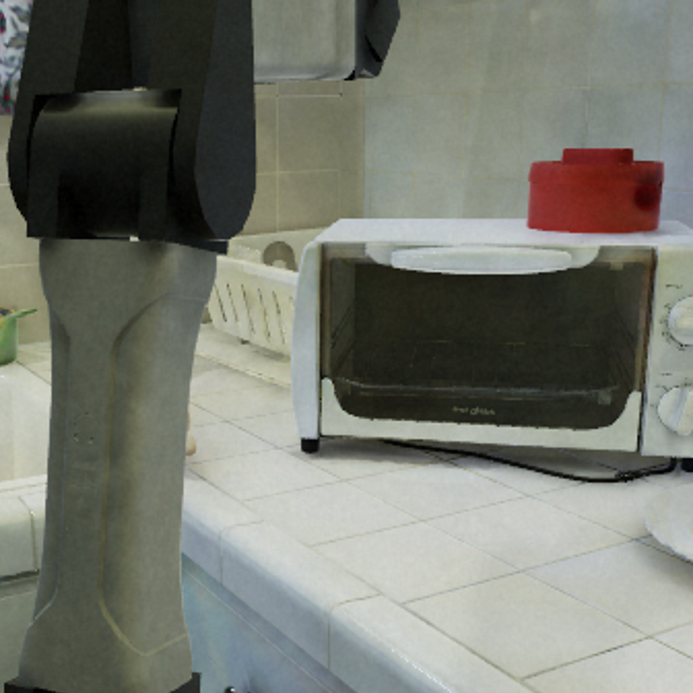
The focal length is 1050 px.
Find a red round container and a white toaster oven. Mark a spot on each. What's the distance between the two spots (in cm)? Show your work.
Red round container: at (568, 182), depth ≈ 94.8 cm
White toaster oven: at (427, 361), depth ≈ 93.5 cm
Gap in the image plane ≈ 20.7 cm
Depth gap = 94.8 - 93.5 = 1.3 cm
Total distance = √(gap in the image plane² + depth gap²) = √(20.7² + 1.3²) = 20.7 cm
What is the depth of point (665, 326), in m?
0.88
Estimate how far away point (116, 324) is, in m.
0.43
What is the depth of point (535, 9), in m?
1.30
